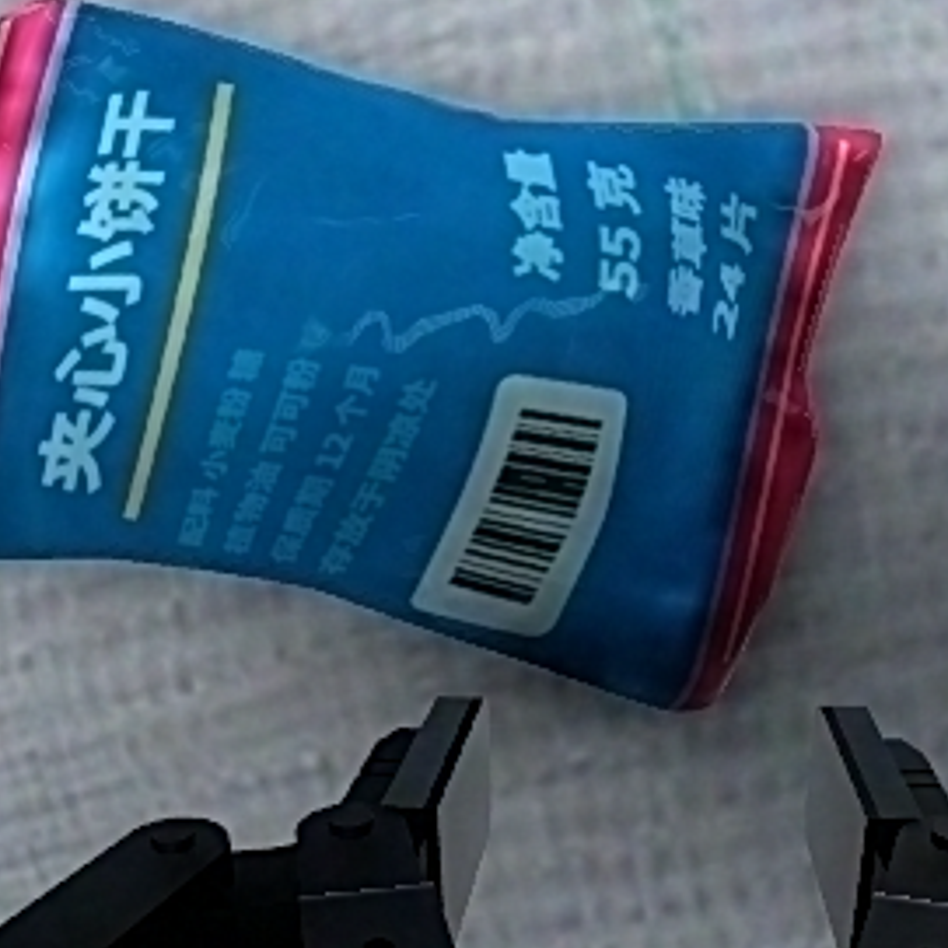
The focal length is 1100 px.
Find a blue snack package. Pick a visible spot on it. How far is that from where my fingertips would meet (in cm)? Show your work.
Where the fingertips would meet: at (650, 777), depth ≈ 15.3 cm
Blue snack package: at (113, 351), depth ≈ 18.4 cm
Forward = object depth - fingertip depth = 18.4 - 15.3 = 3.1 cm
Right of the fingertips ≈ -9.7 cm
Down from the fingertips ≈ -7.0 cm
Straight-line distance = sqrt(forward^2 + right^2 + down^2) = sqrt(3.1^2 + (-9.7)^2 + (-7.0)^2) = 12.4 cm
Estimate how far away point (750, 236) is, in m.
0.191
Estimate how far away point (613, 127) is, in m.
0.191
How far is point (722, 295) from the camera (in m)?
0.188
